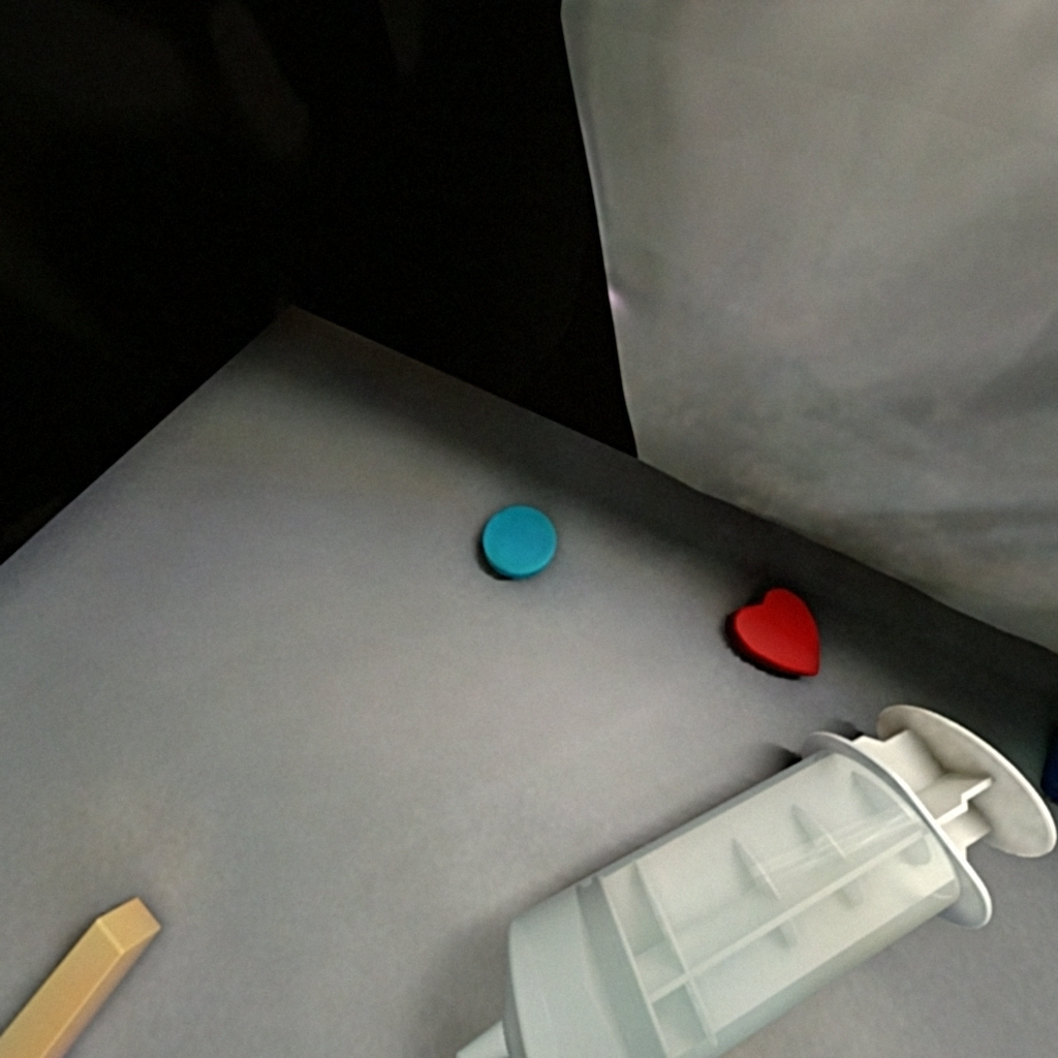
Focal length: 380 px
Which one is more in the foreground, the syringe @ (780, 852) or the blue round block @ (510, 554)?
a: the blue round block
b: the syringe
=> b
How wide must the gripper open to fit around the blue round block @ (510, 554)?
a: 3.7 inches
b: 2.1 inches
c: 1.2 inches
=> b
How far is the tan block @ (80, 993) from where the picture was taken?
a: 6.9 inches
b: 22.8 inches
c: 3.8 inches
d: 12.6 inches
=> a
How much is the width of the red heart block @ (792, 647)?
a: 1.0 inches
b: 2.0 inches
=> b
